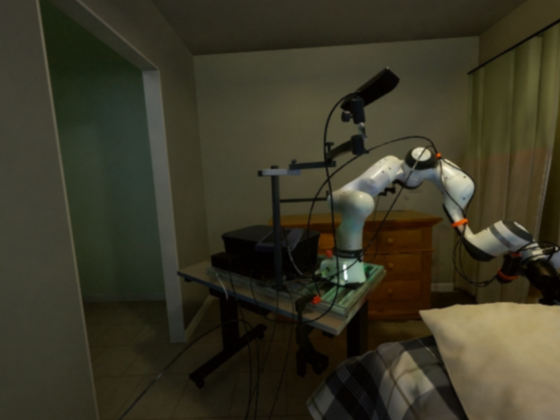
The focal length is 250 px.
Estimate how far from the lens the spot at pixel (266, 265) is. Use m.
1.3
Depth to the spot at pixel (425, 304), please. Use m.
2.1
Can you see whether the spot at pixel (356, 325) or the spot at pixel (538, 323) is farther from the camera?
spot at pixel (356, 325)
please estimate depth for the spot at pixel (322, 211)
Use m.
2.5
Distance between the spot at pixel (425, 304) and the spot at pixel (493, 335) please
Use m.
1.6
